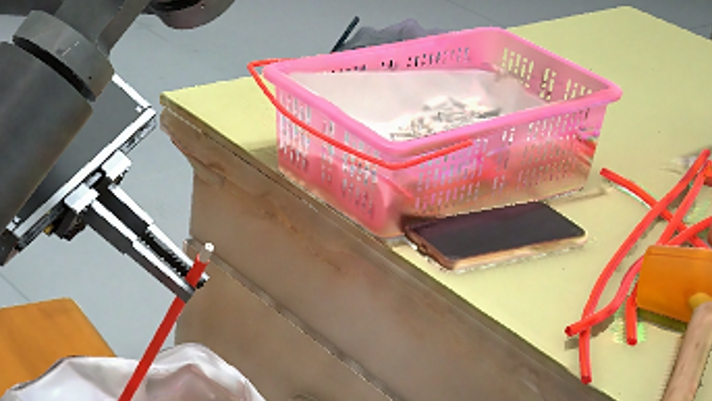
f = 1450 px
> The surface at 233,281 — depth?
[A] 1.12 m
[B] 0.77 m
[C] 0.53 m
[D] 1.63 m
[D]
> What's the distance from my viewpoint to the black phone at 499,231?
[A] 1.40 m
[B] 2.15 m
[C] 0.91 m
[A]
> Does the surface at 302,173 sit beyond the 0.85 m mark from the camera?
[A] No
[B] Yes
[B]
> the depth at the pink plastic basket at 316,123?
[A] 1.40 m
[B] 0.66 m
[A]
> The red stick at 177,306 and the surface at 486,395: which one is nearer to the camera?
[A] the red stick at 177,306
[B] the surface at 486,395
[A]
